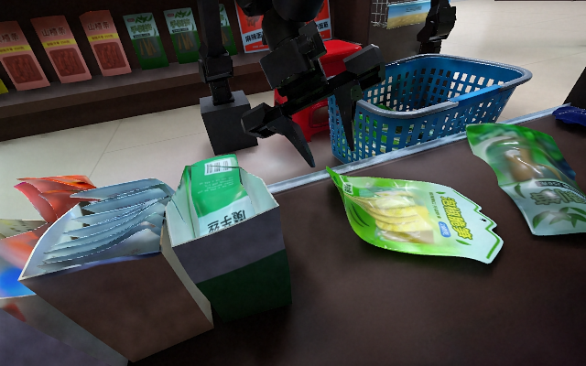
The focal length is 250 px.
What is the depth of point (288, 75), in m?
0.252
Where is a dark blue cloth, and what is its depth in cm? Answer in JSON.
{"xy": [571, 113], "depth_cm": 45.2}
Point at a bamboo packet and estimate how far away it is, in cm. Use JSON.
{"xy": [527, 150], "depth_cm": 38.0}
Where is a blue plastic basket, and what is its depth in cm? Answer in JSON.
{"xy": [401, 118], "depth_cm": 41.8}
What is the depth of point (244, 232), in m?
0.168
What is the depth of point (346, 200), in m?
0.311
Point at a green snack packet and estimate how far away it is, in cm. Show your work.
Position in the image: (456, 233)
Edges: (344, 206), (492, 229)
Apparent span = √((492 - 344)² + (229 - 206)²) = 150 px
Real span ≈ 17.2 cm
Distance = focal length · real span / apparent span = 250 · 17.2 / 150 = 28.7 cm
